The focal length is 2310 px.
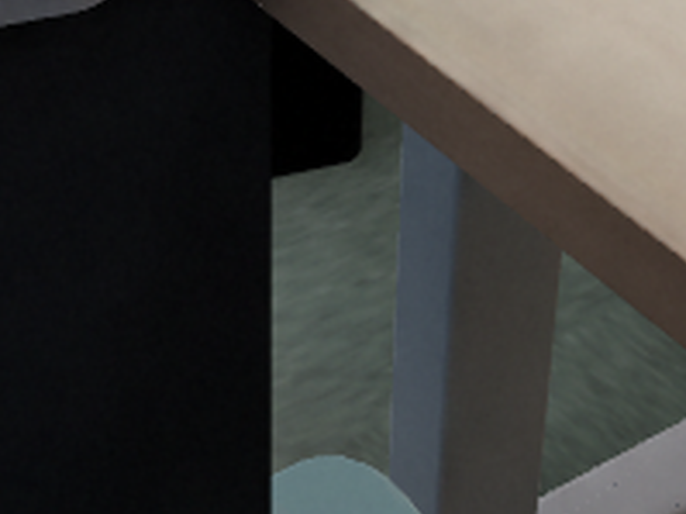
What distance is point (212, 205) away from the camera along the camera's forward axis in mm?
683

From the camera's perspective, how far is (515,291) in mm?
1246

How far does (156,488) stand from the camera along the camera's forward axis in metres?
0.738

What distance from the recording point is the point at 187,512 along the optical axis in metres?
0.753

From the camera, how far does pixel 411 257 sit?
1.232m

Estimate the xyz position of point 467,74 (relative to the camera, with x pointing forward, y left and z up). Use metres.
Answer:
(0.567, -0.031, 0.045)

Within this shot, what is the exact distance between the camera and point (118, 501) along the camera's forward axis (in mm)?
732

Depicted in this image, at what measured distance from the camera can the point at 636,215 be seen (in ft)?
1.718

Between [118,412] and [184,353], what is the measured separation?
0.088ft

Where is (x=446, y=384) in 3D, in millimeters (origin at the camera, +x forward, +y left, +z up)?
(1254, -56, -69)

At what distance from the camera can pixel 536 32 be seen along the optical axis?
0.583m

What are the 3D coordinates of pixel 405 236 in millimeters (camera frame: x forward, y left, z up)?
(1230, -33, 11)

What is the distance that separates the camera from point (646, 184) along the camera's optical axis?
533mm
